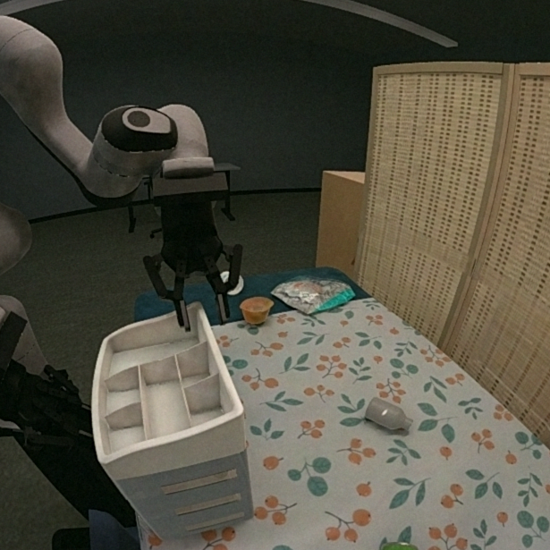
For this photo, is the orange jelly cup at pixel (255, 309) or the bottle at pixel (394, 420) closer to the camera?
the bottle

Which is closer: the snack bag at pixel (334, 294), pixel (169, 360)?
pixel (169, 360)

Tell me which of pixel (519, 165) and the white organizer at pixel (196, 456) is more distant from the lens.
pixel (519, 165)

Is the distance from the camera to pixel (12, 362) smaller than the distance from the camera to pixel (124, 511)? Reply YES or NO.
YES

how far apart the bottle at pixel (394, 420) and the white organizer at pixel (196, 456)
0.38 m

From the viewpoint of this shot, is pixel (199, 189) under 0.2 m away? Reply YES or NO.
NO

